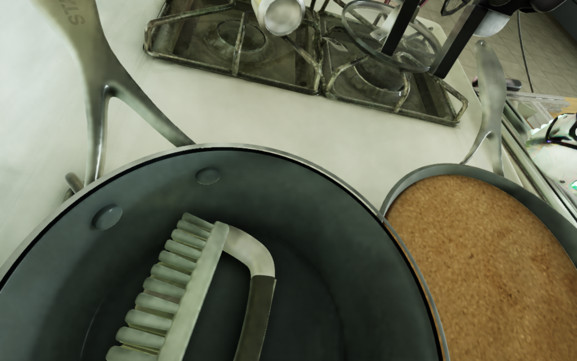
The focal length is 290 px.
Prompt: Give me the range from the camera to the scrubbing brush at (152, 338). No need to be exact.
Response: 12 centimeters

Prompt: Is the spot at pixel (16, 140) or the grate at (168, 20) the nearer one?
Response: the spot at pixel (16, 140)

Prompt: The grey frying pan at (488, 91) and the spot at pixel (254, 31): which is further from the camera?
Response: the spot at pixel (254, 31)

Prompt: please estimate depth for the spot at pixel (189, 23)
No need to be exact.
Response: 41 centimeters

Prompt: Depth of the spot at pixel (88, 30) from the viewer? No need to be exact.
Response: 13 centimeters

